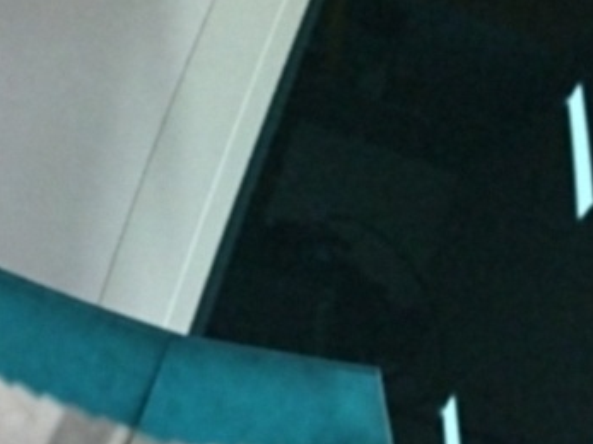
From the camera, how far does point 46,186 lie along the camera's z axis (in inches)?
8.13

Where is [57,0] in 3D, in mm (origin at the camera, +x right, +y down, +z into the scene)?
(-98, -89, 212)

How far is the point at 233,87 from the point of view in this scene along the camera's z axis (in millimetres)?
206

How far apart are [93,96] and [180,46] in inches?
1.51

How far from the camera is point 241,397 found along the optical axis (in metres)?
0.077

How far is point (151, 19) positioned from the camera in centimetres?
21.0

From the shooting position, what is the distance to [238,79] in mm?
206

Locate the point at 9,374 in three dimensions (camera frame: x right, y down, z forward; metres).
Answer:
(-0.042, 0.023, 0.076)

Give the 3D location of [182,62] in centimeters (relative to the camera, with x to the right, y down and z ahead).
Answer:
(-4.3, -5.9, 20.8)

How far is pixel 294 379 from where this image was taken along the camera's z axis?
80mm

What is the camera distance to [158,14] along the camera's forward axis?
0.688ft

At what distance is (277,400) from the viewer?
0.079 metres

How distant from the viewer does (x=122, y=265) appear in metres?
0.203
